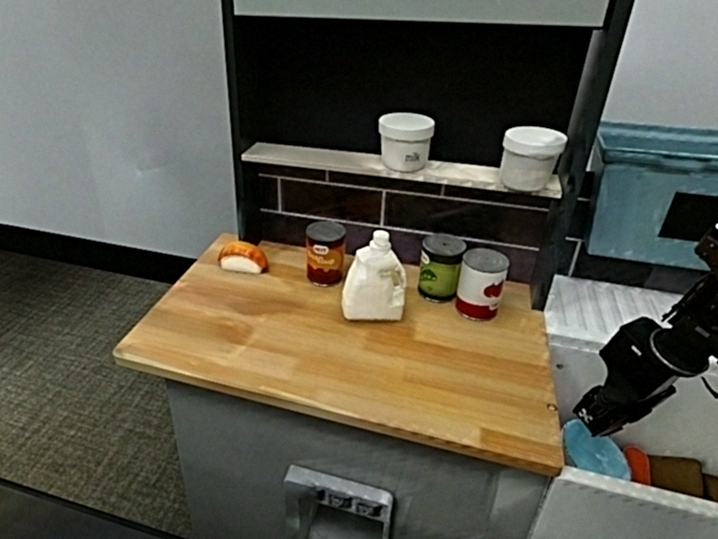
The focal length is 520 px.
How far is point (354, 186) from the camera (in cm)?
59.5
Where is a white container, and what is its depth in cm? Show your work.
Position in the image: (416, 135)
Endpoints: (382, 142), (430, 142)
Size in pixels = 430 − 382 = 48 px
Actual size ≈ 4.7 cm
Depth = focal length × actual size ÷ size in pixels = 520 × 4.7 ÷ 48 = 50.9 cm
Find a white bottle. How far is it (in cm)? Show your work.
Position in the image: (367, 284)
Endpoints: (345, 281), (406, 287)
Size in pixels = √((406 − 345)² + (287 − 281)²) = 61 px
Actual size ≈ 6.0 cm
Depth = focal length × actual size ÷ size in pixels = 520 × 6.0 ÷ 61 = 51.1 cm
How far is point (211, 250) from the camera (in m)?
0.65
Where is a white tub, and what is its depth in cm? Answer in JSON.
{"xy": [520, 162], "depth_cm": 47.0}
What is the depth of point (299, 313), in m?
0.54
